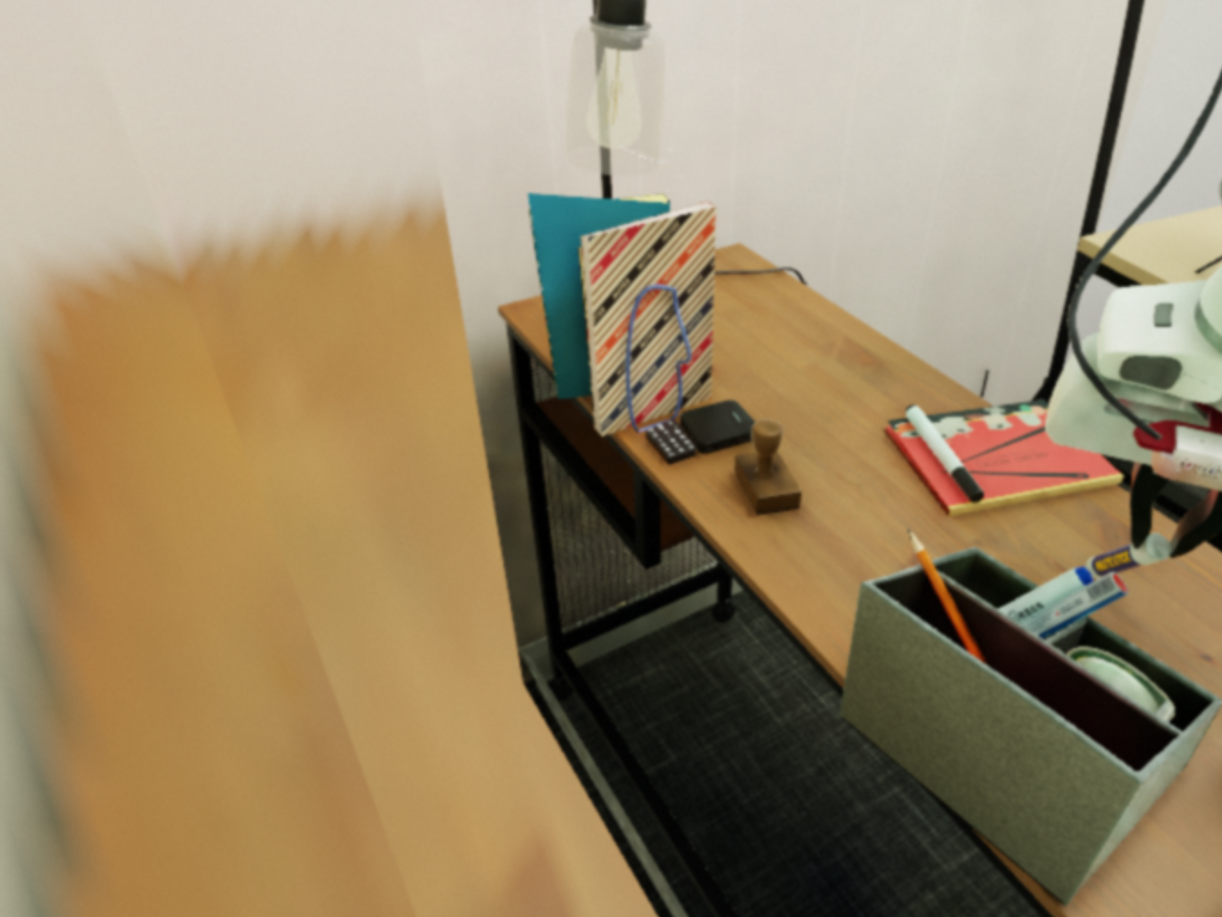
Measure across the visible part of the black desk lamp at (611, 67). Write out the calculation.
Real span ≈ 9.0 cm
Edge pixels: (568, 68), (665, 66)
Span in the image = √((665 - 568)² + (68 - 66)²) = 97 px
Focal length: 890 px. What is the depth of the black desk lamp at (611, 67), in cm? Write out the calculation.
Depth = focal length · real span / span in the image = 890 · 9.0 / 97 = 82.6 cm
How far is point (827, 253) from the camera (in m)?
1.41
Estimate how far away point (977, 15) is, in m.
1.32
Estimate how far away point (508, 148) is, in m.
1.04
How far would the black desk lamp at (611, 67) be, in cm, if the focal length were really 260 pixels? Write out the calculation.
Depth = focal length · real span / span in the image = 260 · 9.0 / 97 = 24.1 cm
